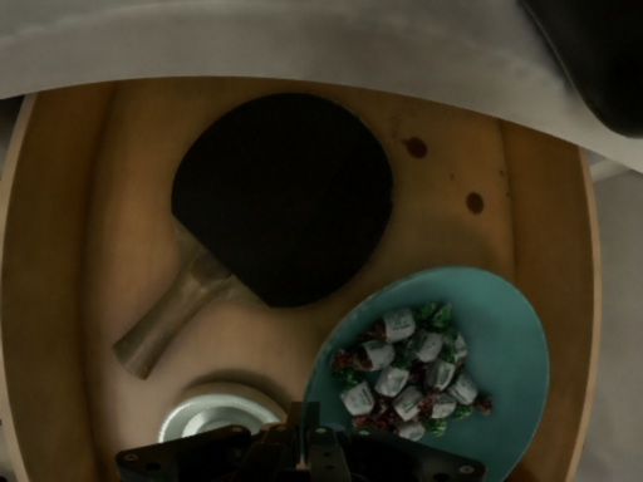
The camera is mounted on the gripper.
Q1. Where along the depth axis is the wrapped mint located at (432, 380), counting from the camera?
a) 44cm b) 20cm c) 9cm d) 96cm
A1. b)

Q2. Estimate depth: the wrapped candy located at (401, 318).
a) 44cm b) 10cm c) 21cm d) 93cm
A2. c)

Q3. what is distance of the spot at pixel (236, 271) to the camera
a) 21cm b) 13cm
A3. a)

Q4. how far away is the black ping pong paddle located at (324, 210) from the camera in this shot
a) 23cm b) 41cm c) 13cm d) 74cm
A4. a)

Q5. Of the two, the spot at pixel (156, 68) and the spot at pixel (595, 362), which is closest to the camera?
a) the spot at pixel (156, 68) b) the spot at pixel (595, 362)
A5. a)

